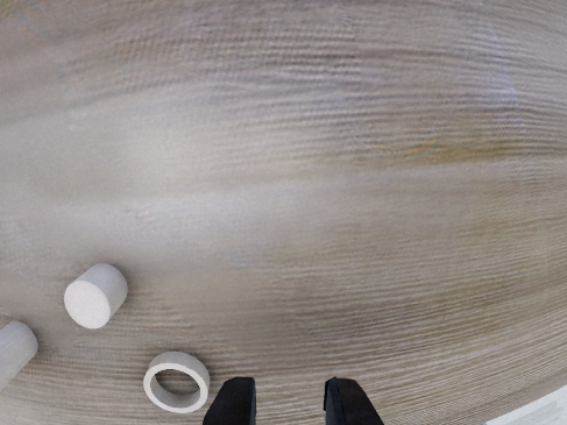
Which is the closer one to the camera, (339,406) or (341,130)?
(339,406)

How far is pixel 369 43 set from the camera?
182mm

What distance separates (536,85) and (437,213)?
0.413 ft

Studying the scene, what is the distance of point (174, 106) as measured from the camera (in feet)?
0.59

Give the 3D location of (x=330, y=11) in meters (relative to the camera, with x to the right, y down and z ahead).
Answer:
(0.027, -0.115, 0.177)

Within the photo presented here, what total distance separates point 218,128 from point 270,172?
0.04m

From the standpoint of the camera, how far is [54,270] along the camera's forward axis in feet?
0.62

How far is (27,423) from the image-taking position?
20.8cm

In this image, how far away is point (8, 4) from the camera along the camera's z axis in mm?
154

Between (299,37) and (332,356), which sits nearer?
(299,37)

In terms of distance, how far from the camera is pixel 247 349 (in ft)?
0.68

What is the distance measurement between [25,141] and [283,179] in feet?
0.53

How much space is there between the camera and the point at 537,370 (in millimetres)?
242

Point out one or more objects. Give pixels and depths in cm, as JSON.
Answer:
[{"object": "light wooden ring", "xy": [155, 367], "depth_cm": 19.0}, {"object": "short light wooden cylinder", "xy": [101, 288], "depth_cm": 16.5}]

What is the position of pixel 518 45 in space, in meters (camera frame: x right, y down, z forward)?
(0.166, -0.116, 0.189)

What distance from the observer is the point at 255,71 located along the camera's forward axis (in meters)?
0.18

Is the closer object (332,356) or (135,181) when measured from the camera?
(135,181)

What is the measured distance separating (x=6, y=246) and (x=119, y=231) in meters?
0.09
